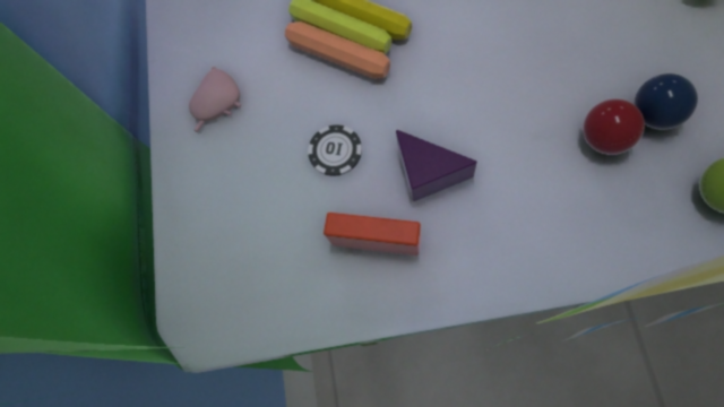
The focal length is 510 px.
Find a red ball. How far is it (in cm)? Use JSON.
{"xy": [609, 118], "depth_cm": 31.4}
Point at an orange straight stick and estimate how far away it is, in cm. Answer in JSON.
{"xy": [365, 55], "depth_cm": 36.9}
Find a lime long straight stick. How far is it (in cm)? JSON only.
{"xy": [316, 10], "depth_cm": 38.7}
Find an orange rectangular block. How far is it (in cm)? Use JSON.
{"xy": [402, 236], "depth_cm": 31.1}
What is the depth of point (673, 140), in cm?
34.0
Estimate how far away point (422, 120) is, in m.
0.367
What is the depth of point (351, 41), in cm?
38.0
